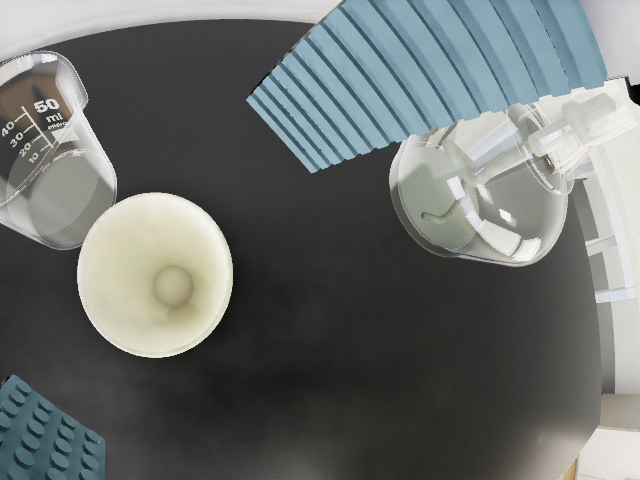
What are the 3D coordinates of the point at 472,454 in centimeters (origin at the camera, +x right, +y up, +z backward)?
(9.0, -12.7, -13.4)

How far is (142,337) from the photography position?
7.7cm

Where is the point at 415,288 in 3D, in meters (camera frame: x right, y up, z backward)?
(0.047, -0.024, -0.144)

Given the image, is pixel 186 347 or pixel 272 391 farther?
pixel 272 391

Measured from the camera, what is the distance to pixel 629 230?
333mm

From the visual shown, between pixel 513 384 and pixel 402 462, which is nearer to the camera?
pixel 402 462

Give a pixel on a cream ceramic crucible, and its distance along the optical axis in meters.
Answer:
(183, 290), 0.107 meters

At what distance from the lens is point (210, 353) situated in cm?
10.7

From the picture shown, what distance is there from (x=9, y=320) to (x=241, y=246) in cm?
11.2

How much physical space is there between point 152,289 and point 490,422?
195 millimetres

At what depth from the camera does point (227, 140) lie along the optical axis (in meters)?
0.129

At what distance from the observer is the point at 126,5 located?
0.398 feet

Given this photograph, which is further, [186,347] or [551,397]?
[551,397]

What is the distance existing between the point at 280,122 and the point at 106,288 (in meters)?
0.070

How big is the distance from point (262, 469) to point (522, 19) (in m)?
0.149

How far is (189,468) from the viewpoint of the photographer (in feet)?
0.300

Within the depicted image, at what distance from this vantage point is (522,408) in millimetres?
154

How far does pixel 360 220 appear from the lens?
142 millimetres
